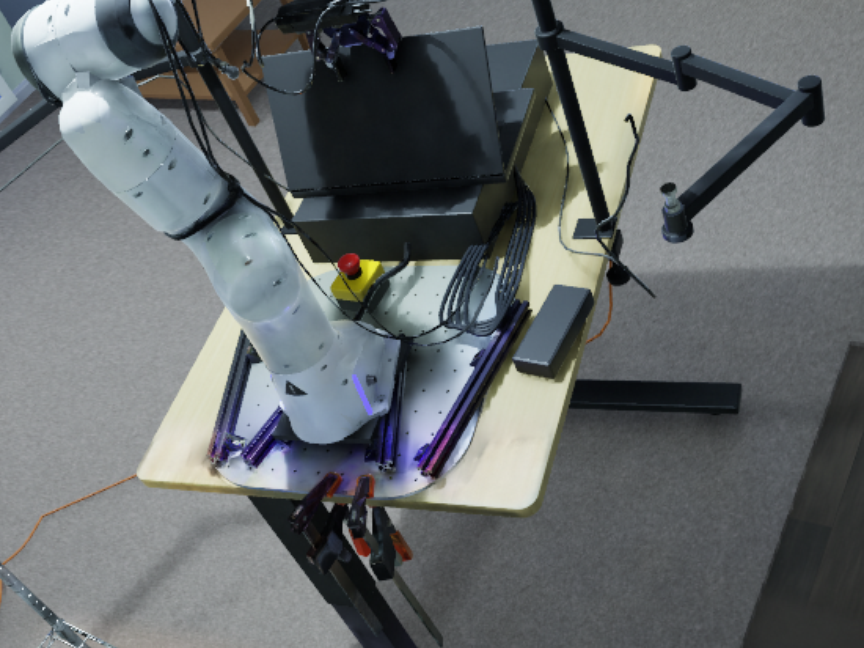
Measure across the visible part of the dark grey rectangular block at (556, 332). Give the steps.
Physical span ≈ 7.0 cm
Edges: (534, 319), (574, 342)
Span in pixels = √((574 − 534)² + (342 − 319)²) = 46 px
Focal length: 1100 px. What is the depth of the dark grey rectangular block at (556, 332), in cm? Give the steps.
Depth = focal length × physical span ÷ span in pixels = 1100 × 7.0 ÷ 46 = 167.4 cm
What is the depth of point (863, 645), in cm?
229.5
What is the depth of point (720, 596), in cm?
246.9
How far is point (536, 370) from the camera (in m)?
1.62
